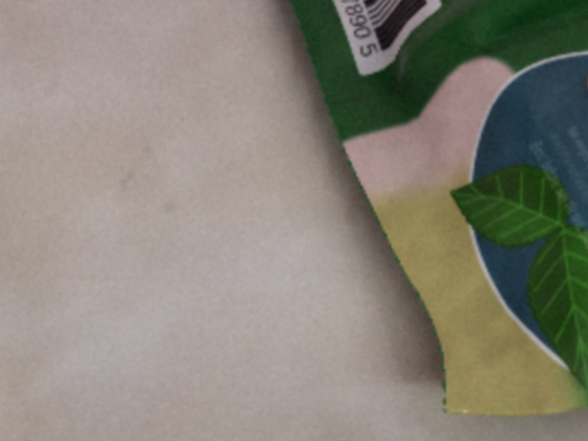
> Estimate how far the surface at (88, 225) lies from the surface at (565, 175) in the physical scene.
about 8.2 cm
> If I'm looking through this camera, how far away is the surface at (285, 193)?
about 25.9 cm
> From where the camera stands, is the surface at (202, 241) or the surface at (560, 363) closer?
the surface at (560, 363)
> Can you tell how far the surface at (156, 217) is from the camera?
about 25.9 cm
